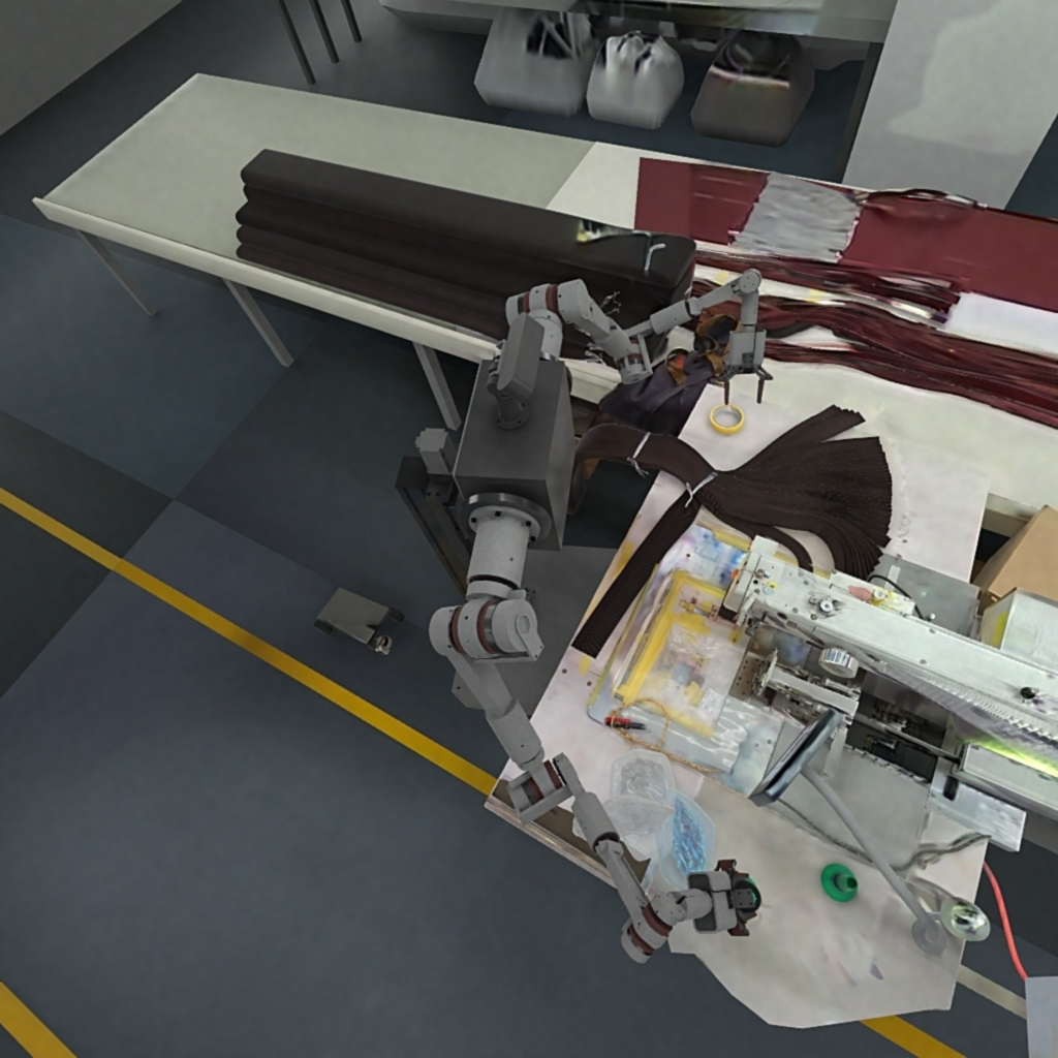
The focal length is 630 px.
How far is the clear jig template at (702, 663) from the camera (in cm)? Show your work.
Real size ≈ 33.5 cm
Opposite edges: (664, 740), (725, 619)
Size in the image = √((725 - 664)² + (740 - 619)²) = 136 px
Distance from the camera = focal length · real size / size in the image = 630 · 33.5 / 136 = 155.2 cm
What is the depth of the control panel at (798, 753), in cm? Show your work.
Real size ≈ 23.5 cm
Opposite edges: (756, 805), (835, 709)
Size in the image = √((835 - 756)² + (805 - 709)²) = 124 px
Distance from the camera = focal length · real size / size in the image = 630 · 23.5 / 124 = 119.4 cm
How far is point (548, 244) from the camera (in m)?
2.048
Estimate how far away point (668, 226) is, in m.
2.396
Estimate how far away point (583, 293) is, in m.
1.345
